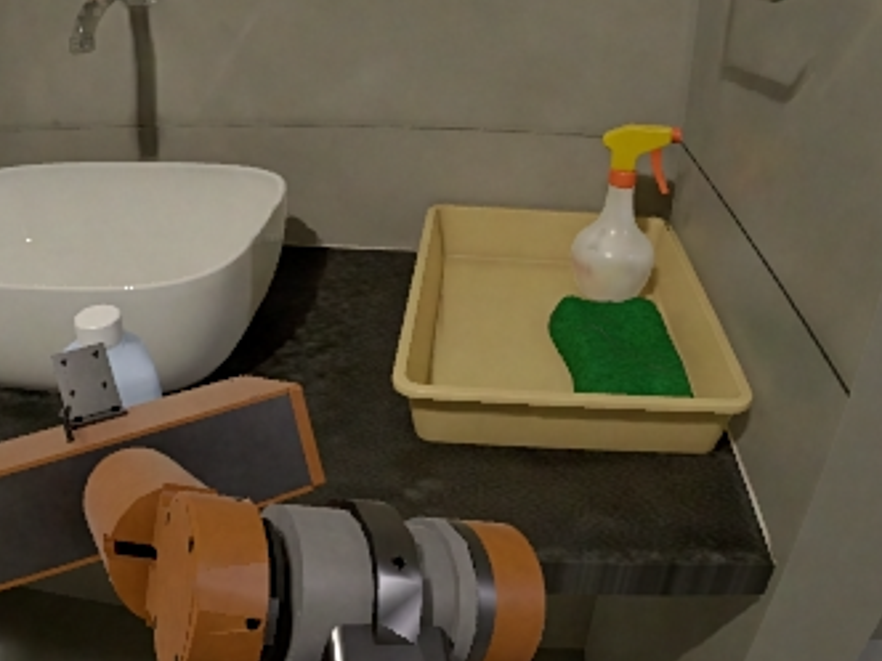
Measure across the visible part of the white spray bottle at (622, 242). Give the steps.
Physical span ≈ 8.7 cm
Edge pixels: (573, 242), (650, 242)
Apparent span = 650 - 573 = 77 px
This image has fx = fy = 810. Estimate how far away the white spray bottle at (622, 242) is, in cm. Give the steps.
Distance = focal length · physical span / apparent span = 810 · 8.7 / 77 = 91.5 cm
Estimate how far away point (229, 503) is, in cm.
17.5
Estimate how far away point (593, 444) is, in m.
0.665
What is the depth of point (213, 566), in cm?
15.7
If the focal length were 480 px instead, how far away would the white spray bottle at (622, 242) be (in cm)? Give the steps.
Distance = focal length · physical span / apparent span = 480 · 8.7 / 77 = 54.2 cm
